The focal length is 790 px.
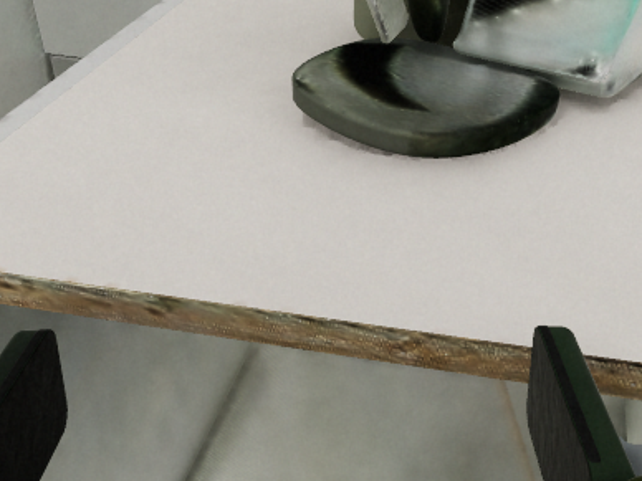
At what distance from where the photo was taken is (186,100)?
0.339 metres

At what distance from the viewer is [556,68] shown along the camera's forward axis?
0.299 m

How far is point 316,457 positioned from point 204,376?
0.311 feet

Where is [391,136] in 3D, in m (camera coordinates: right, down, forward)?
(0.026, -0.038, 0.283)

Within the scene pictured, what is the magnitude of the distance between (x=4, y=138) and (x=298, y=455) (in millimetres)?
328

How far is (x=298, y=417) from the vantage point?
1.935 feet

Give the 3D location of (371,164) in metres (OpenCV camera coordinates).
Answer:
(0.019, -0.028, 0.287)

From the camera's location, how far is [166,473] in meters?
0.520

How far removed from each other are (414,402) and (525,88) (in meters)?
0.344

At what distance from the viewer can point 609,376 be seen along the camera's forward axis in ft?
0.674

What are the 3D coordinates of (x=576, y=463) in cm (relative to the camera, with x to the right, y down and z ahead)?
(3.7, 3.2, 11.6)

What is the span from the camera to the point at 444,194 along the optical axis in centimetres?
26.9

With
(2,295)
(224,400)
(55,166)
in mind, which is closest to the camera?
(2,295)

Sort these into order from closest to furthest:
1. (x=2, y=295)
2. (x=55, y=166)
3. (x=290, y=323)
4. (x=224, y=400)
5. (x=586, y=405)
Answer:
(x=586, y=405) < (x=290, y=323) < (x=2, y=295) < (x=55, y=166) < (x=224, y=400)

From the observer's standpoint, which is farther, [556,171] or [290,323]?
[556,171]

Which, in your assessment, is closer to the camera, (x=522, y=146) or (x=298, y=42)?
(x=522, y=146)

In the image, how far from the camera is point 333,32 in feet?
1.304

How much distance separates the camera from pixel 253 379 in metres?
0.623

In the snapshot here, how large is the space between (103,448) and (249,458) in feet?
0.488

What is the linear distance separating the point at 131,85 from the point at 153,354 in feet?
0.601

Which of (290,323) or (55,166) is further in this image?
(55,166)

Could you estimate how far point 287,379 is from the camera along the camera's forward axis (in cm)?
62.1

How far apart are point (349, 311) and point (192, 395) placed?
0.345m
